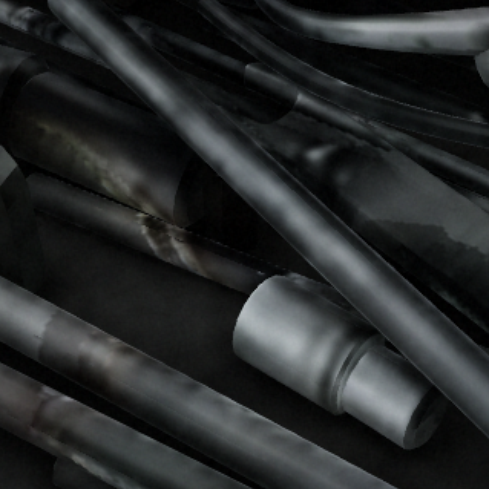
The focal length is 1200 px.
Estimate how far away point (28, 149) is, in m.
0.238
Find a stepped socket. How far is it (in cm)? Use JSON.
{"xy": [374, 380], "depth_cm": 19.7}
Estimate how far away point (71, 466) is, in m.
0.194
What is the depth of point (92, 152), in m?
0.232
